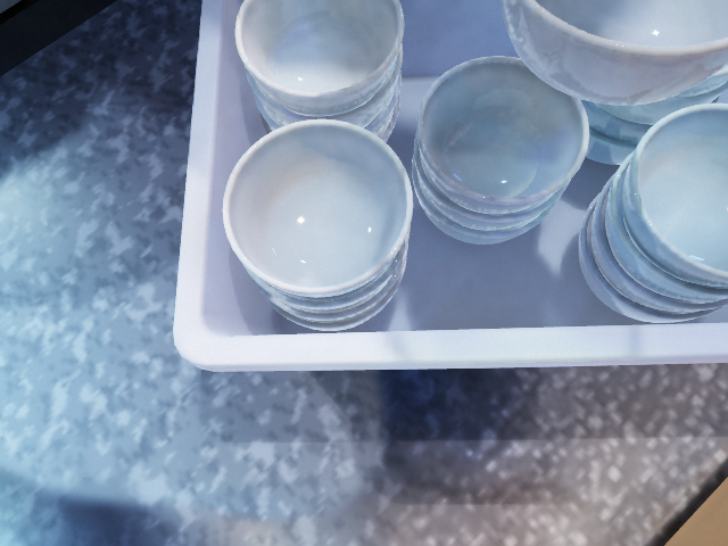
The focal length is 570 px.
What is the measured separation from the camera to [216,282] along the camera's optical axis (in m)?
0.358

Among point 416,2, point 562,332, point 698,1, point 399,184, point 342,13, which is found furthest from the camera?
point 416,2

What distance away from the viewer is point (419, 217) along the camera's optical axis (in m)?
0.484

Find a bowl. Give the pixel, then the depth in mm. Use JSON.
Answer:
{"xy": [324, 229], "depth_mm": 384}

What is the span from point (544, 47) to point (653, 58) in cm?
3.9

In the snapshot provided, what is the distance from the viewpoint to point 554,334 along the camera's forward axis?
0.323 meters

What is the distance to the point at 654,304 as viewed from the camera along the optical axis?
1.254 ft

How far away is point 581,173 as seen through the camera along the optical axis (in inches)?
19.37

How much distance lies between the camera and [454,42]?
1.619 ft

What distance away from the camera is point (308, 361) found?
0.323 meters

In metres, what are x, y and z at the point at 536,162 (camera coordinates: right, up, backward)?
(0.125, 0.081, -0.423)

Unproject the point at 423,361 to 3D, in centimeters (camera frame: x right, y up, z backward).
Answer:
(3.3, -4.9, -32.2)

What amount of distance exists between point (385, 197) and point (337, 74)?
11.5 cm

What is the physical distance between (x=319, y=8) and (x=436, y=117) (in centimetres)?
12.0

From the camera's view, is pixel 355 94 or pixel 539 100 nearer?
pixel 355 94

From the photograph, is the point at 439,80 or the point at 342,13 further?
the point at 342,13

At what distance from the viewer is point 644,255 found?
1.181 feet

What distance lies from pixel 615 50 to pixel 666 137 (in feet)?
0.618
